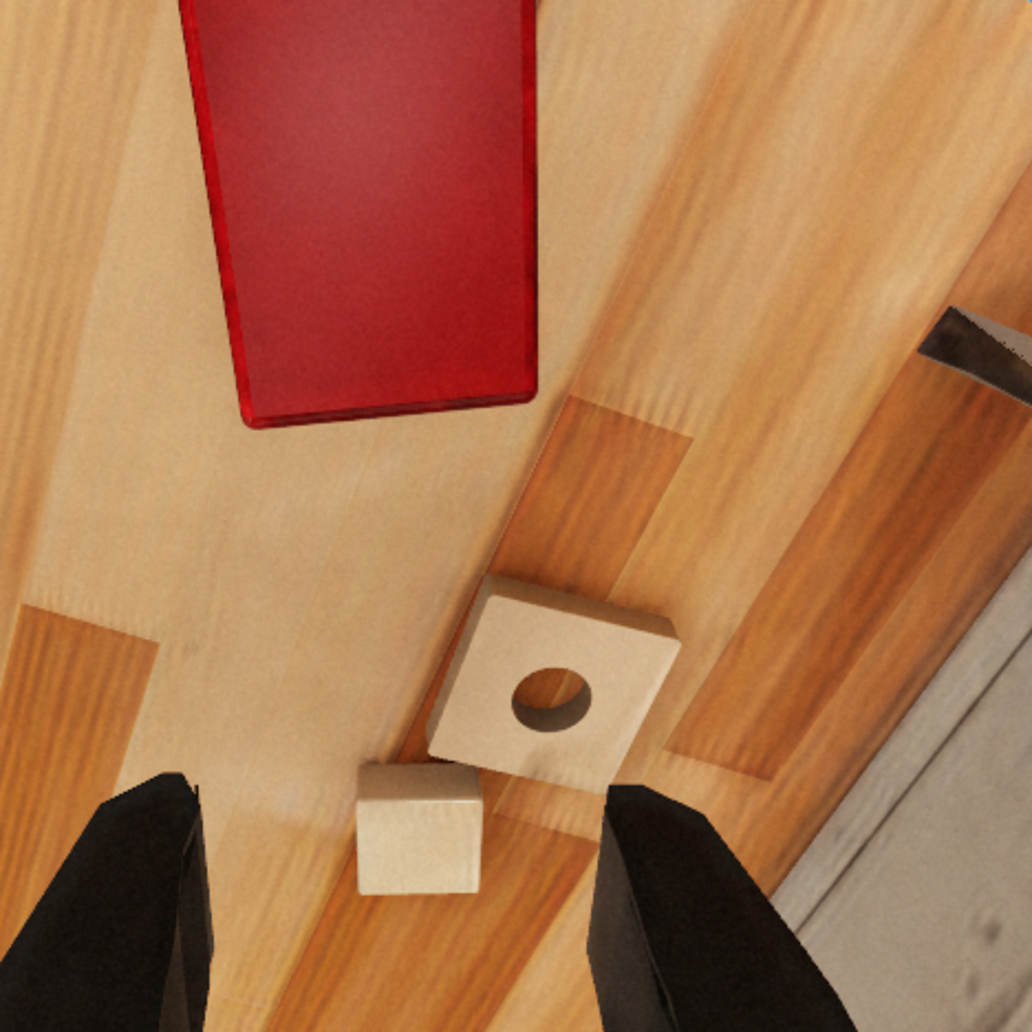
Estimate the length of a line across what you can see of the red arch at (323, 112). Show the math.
Real span: about 3.0 cm
Opposite edges: (194, 114), (537, 110)
Span in the image = sqrt((537 - 194)^2 + (114 - 110)^2) = 343 px
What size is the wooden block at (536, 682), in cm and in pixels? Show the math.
Real span: about 4.5 cm
Opposite edges: (450, 661), (648, 710)
Span in the image = sqrt((648 - 450)^2 + (710 - 661)^2) = 204 px
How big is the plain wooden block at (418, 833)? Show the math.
Real span: about 3.2 cm
Opposite edges: (418, 763), (418, 892)
Span in the image = 892 - 763 = 129 px
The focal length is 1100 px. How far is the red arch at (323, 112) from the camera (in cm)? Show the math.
Distance from the camera = focal length * real span / span in the image = 1100 * 3.0 / 343 = 9.6 cm
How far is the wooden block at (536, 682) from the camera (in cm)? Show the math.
Distance from the camera = focal length * real span / span in the image = 1100 * 4.5 / 204 = 24.3 cm
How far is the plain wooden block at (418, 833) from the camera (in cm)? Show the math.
Distance from the camera = focal length * real span / span in the image = 1100 * 3.2 / 129 = 27.3 cm
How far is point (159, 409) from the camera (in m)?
0.22
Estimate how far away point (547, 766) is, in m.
0.25
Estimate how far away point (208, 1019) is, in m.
0.31
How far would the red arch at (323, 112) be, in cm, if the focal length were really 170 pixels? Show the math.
Distance from the camera = focal length * real span / span in the image = 170 * 3.0 / 343 = 1.5 cm
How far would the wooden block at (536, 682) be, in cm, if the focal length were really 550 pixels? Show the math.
Distance from the camera = focal length * real span / span in the image = 550 * 4.5 / 204 = 12.1 cm
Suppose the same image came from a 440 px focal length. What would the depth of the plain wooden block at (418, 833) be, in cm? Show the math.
Distance from the camera = focal length * real span / span in the image = 440 * 3.2 / 129 = 10.9 cm
